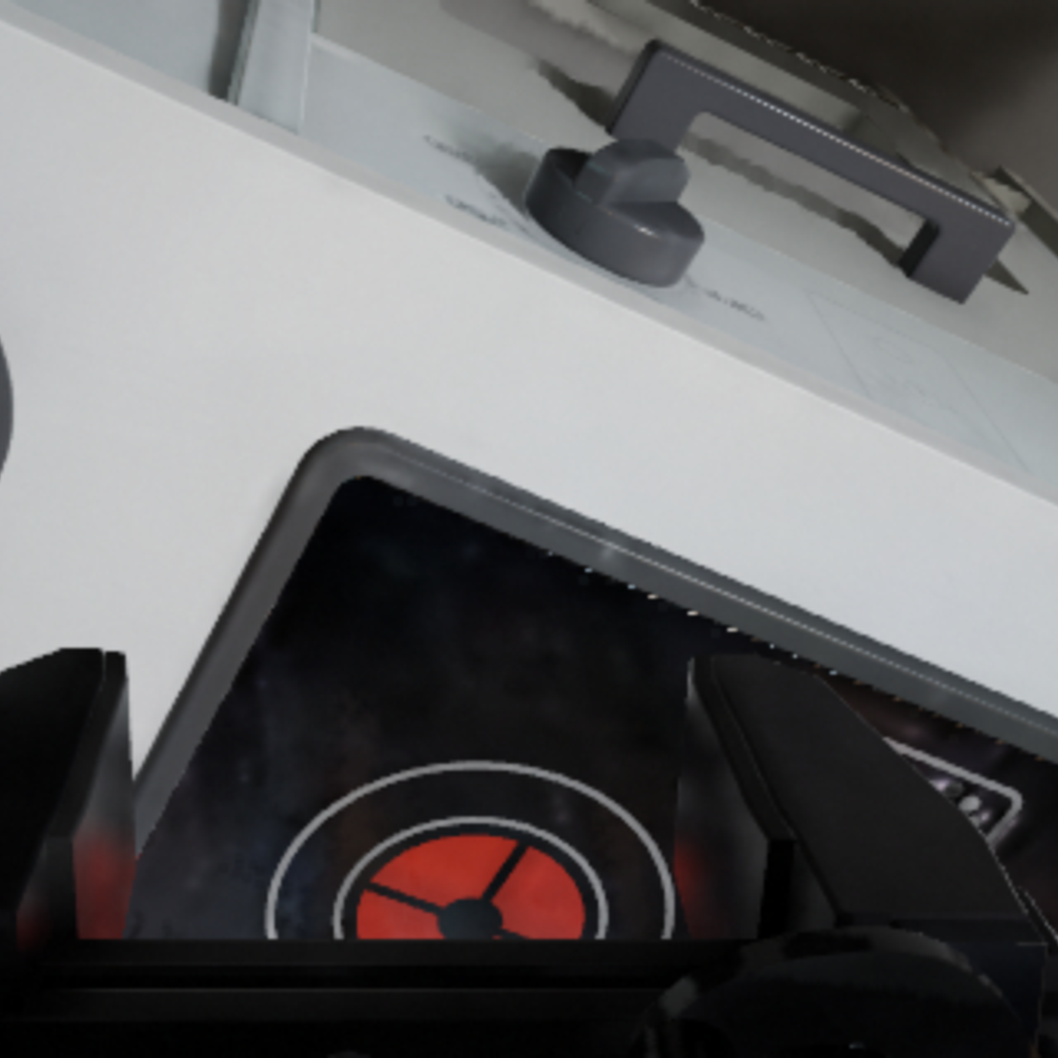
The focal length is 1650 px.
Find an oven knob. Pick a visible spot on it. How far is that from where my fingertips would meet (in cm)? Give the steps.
Where the fingertips would meet: pixel (399, 747), depth: about 16.4 cm
Oven knob: pixel (646, 236), depth: about 33.7 cm
Forward = object depth - fingertip depth = 33.7 - 16.4 = 17.3 cm
Right of the fingertips: about 5.6 cm
Down from the fingertips: about -8.2 cm
Straight-line distance = sqrt(forward^2 + right^2 + down^2) = sqrt(17.3^2 + 5.6^2 + (-8.2)^2) = 19.9 cm
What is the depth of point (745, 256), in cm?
40.6
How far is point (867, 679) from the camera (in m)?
0.334
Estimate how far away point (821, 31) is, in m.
0.817
